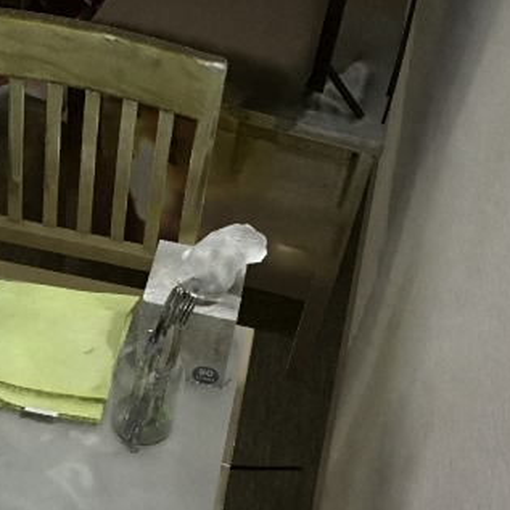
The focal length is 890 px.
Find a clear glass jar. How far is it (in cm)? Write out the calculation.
Location: (131, 404)
Opposite edges: (111, 388), (183, 393)
Apparent size = √((183 - 111)² + (393 - 388)²) = 72 px
Actual size ≈ 7.9 cm
Depth = focal length · actual size / apparent size = 890 · 7.9 / 72 = 97.7 cm
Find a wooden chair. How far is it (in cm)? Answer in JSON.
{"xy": [68, 47], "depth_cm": 141.8}
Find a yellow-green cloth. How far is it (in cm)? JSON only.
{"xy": [63, 330], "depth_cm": 111.5}
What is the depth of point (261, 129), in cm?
169.0
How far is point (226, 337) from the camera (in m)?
1.054
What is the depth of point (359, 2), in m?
1.995
